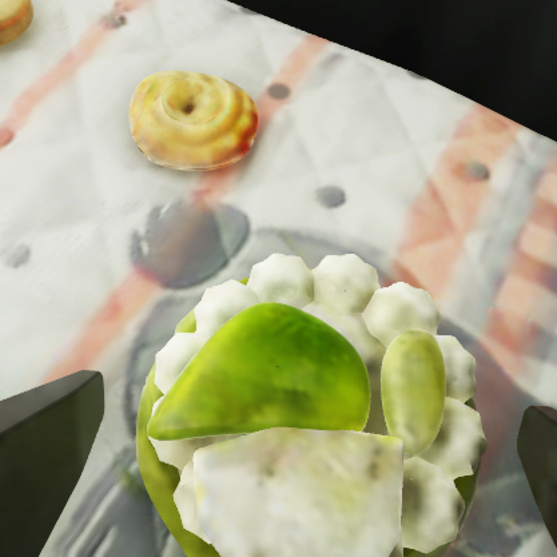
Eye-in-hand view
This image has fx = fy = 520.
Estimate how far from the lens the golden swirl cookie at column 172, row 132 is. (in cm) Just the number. 16.4
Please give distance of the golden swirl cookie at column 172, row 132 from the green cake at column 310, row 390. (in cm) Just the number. 11.2
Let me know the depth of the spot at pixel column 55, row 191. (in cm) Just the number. 16.2
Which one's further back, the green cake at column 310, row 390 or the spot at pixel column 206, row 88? spot at pixel column 206, row 88
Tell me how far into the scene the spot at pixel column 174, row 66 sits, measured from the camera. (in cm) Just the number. 18.9
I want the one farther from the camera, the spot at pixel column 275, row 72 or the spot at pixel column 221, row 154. spot at pixel column 275, row 72
